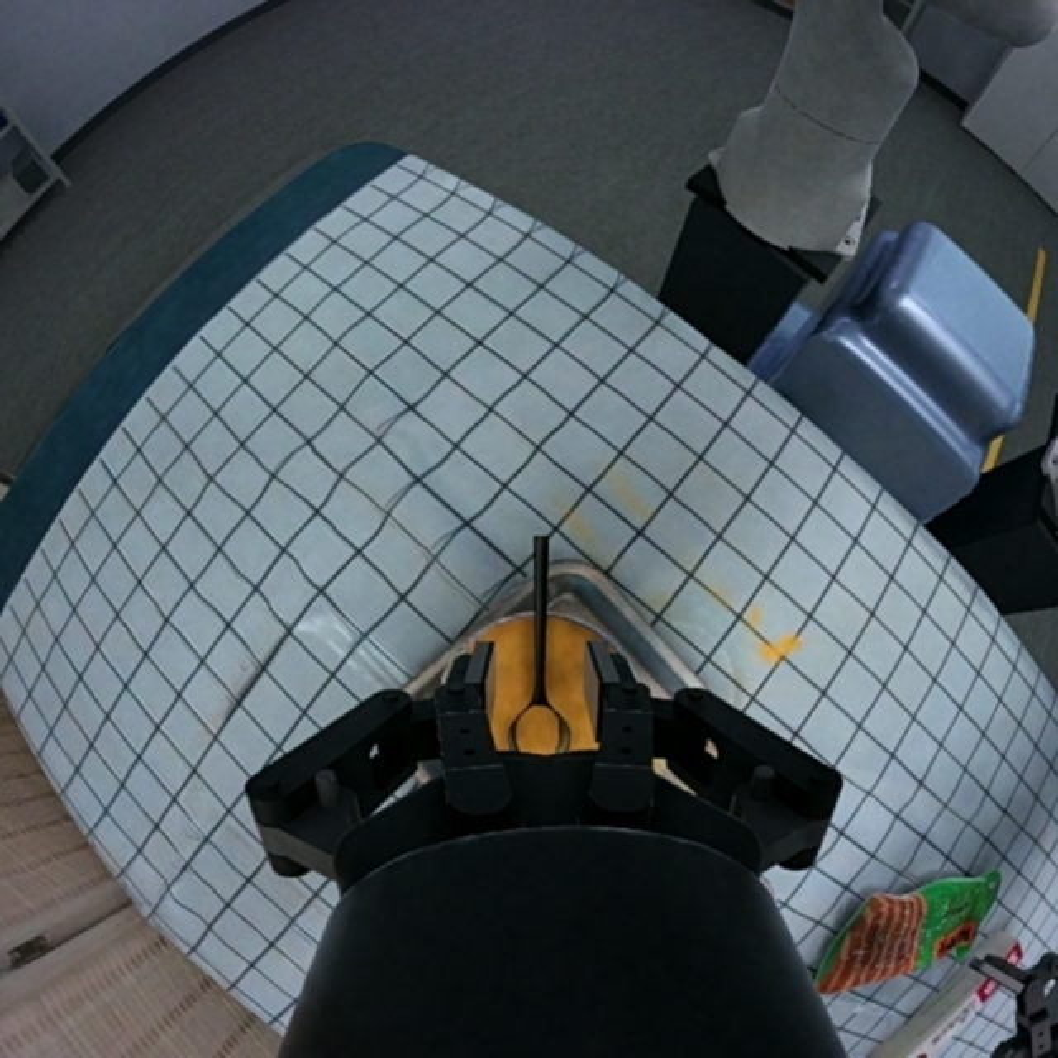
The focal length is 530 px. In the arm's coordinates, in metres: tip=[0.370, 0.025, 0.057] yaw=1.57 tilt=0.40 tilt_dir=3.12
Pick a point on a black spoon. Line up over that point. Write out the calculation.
Black spoon: pixel (541, 589)
Going straight down, the gripper lands at: (534, 661)
Offset right in the image ≈ 0.003 m
Offset up in the image ≈ 0.039 m
Image right, in the arm's axes = (cos(yaw), sin(yaw)) = (cos(1.57), sin(1.57)) = (0.001, 1.000)
Image up, in the arm's axes = (-sin(yaw), cos(yaw)) = (-1.000, 0.001)
Move = offset right × image right + offset up × image up = 0.003 × (0.001, 1.000) + 0.039 × (-1.000, 0.001) = (-0.039, 0.003) m
New position = tip + move = (0.370, 0.025) + (-0.039, 0.003) = (0.331, 0.028) m
Distance to move = √((-0.039)² + 0.003²) = 0.039 m
Lined up to begin with (within 0.02 m)? 0.039 ≥ 0.02, so no
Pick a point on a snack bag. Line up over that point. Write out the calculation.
Snack bag: pixel (931, 921)
Going straight down, the gripper lands at: (534, 661)
Offset right in the image ≈ 0.325 m
Offset up in the image ≈ -0.248 m
Image right, in the arm's axes = (cos(yaw), sin(yaw)) = (cos(1.57), sin(1.57)) = (0.001, 1.000)
Image up, in the arm's axes = (-sin(yaw), cos(yaw)) = (-1.000, 0.001)
Move = offset right × image right + offset up × image up = 0.325 × (0.001, 1.000) + (-0.248) × (-1.000, 0.001) = (0.248, 0.325) m
New position = tip + move = (0.370, 0.025) + (0.248, 0.325) = (0.618, 0.350) m
Distance to move = √(0.248² + 0.325²) = 0.409 m
Lined up to begin with (within 0.02 m)? 0.409 ≥ 0.02, so no
